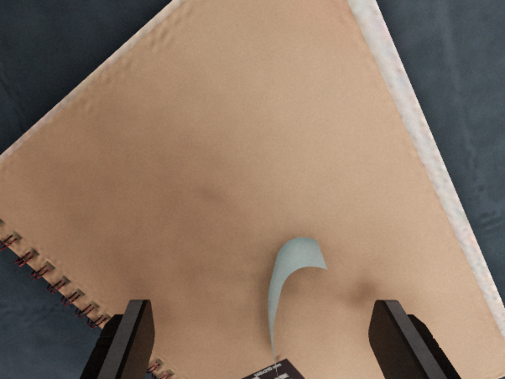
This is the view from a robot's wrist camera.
- Should the end effector go left or right so it's aligned with the point at 168,366? Return JSON.
- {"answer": "left"}
- teleop check: sideways distance from claw to the point at 195,339? I need it in centimetres. Return JSON. Positive means right.
- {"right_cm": -3}
- Which direction along each gripper axis, and how far, to get the fingertips on the point at 310,144? I need it in centimetres. Return JSON. Count right and down and forward as positive.
- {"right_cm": 2, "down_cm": -6, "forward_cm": 1}
